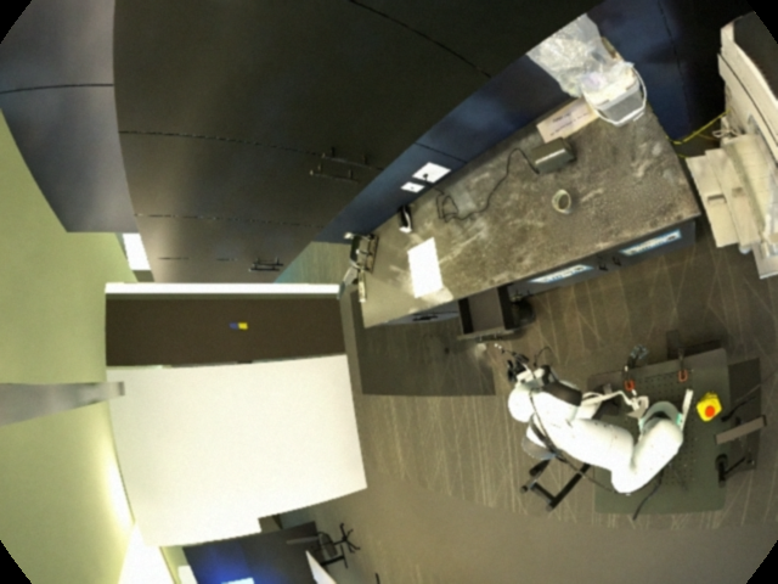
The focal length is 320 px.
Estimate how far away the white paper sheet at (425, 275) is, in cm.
179.2
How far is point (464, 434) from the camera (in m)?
2.550
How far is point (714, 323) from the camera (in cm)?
105.4
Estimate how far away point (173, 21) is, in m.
0.295
